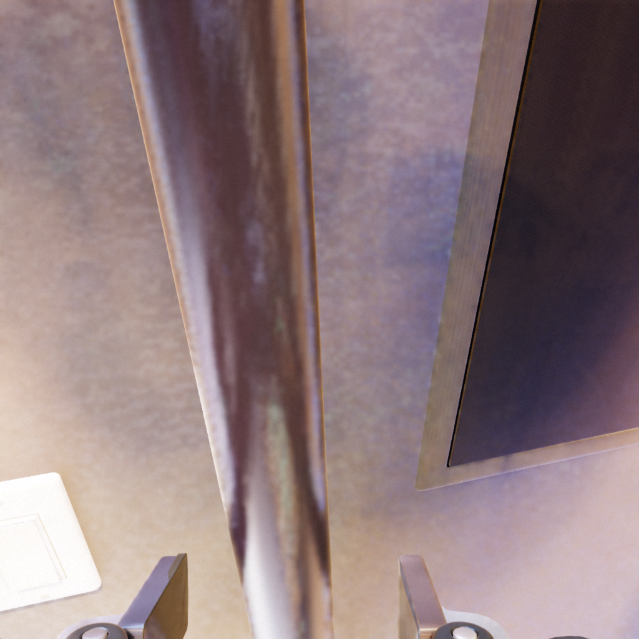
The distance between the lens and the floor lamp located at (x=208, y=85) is 6.8 centimeters.
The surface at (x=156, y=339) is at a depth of 30.1 centimeters.
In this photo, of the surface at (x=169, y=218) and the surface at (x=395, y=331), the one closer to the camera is the surface at (x=169, y=218).
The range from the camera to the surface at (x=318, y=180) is 27.2 centimeters.
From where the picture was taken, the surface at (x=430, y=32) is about 24.6 centimeters away.
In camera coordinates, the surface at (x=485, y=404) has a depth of 39.0 centimeters.
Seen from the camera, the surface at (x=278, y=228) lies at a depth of 8.0 centimeters.
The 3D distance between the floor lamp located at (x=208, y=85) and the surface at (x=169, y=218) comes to 2.0 centimeters.
